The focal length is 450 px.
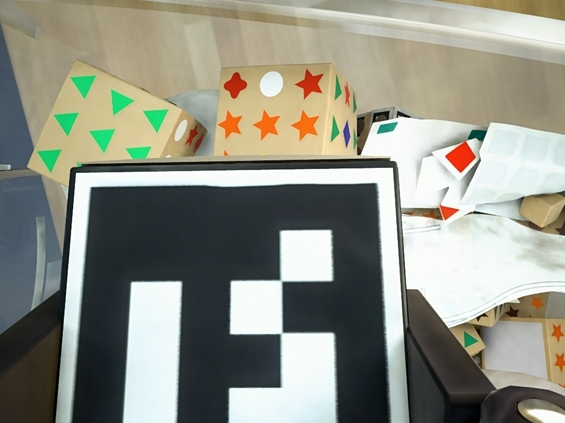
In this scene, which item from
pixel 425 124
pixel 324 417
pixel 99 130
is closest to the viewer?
pixel 324 417

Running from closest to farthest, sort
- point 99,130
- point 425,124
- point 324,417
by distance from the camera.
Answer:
1. point 324,417
2. point 99,130
3. point 425,124

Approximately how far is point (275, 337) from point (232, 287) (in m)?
0.01

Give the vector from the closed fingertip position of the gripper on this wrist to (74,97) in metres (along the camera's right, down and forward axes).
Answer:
(-0.088, -0.077, 0.112)

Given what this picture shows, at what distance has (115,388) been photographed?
0.07 m

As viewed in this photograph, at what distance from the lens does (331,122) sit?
0.655 feet

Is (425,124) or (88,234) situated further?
(425,124)

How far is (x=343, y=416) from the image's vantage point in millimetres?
68

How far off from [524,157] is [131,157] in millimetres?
223

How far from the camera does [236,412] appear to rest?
6.9 centimetres

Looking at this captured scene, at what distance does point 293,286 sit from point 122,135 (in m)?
0.16

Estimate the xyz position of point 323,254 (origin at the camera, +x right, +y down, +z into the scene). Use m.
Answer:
(0.007, 0.007, 0.073)

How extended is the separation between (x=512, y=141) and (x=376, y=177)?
230 millimetres

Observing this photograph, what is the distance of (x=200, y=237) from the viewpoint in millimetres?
74

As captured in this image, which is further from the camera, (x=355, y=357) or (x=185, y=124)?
(x=185, y=124)

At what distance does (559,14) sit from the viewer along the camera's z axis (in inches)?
16.89

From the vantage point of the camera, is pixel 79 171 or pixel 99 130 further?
pixel 99 130

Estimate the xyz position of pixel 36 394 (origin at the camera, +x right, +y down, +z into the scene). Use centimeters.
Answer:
(-3.6, 2.7, 6.5)

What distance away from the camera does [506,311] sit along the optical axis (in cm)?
37.2

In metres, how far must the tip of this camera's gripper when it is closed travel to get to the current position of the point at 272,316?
0.03

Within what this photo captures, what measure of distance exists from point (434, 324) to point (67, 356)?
0.193 feet

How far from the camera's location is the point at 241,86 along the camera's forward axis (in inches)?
8.35

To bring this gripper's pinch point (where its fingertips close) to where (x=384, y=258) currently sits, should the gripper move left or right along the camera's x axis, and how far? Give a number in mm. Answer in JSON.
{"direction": "right", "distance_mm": 25}

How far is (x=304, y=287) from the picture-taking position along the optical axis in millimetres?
72

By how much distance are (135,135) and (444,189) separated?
0.20m

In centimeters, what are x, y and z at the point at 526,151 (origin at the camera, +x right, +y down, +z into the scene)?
(14.5, -3.6, 26.8)

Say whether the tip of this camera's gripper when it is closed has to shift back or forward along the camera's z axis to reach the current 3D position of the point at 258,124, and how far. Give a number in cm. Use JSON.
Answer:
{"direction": "forward", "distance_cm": 11.3}
